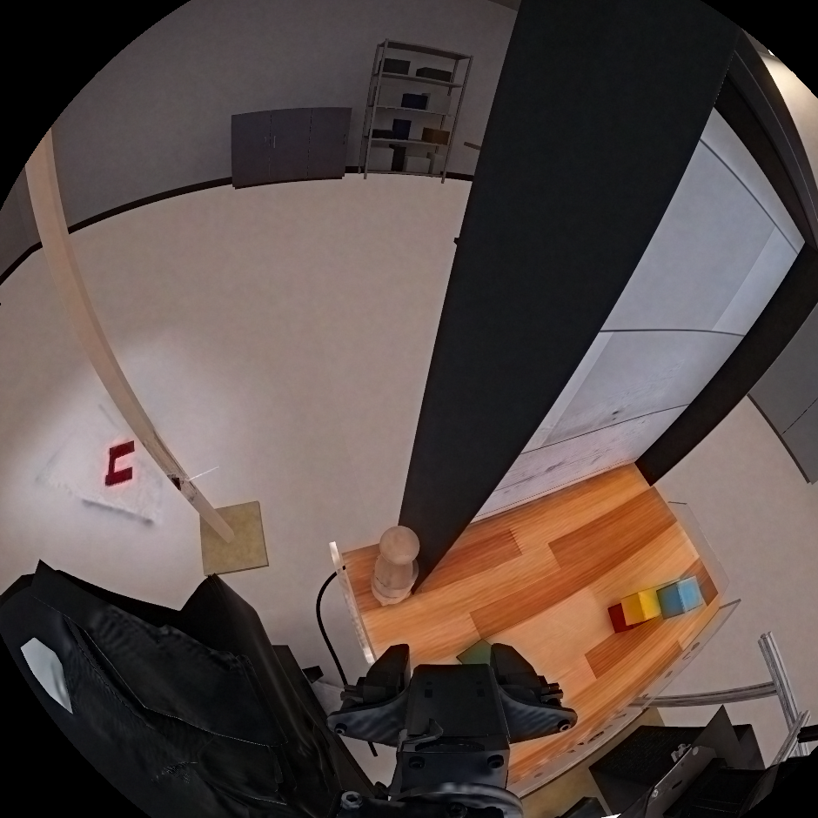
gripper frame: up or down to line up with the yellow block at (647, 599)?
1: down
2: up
1
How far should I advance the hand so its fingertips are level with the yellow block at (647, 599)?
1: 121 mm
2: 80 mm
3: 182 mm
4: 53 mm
2
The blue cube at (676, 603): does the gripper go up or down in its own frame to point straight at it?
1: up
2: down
2
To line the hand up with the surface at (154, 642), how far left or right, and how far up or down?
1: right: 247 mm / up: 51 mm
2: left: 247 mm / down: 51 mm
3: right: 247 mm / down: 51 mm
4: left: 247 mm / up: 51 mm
2
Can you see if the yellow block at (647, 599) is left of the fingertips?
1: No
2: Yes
1
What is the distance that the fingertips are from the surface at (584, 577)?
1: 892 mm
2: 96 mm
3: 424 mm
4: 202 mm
4
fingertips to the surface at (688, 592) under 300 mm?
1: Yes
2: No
1
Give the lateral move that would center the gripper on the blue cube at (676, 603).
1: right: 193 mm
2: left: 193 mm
1
